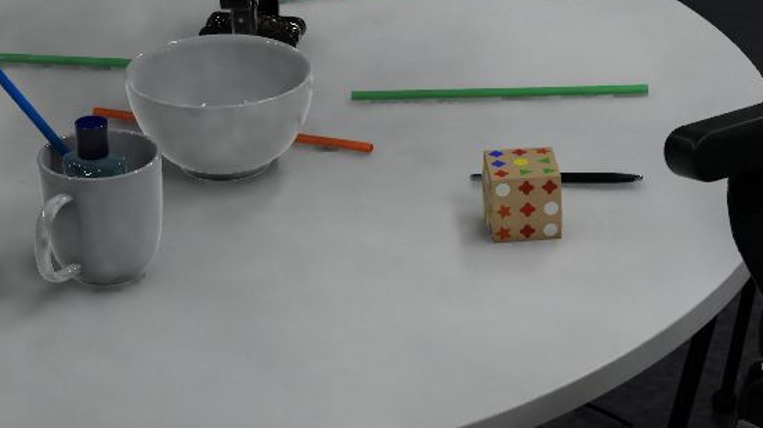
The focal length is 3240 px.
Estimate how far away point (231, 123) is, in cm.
253.0
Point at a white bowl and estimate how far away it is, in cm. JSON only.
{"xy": [199, 95], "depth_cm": 266.5}
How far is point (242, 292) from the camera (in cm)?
241.3
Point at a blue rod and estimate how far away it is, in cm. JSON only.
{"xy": [13, 94], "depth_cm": 241.8}
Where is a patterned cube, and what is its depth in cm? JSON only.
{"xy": [524, 205], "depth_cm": 245.8}
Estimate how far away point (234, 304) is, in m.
2.395
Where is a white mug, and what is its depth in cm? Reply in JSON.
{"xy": [118, 210], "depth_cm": 238.7}
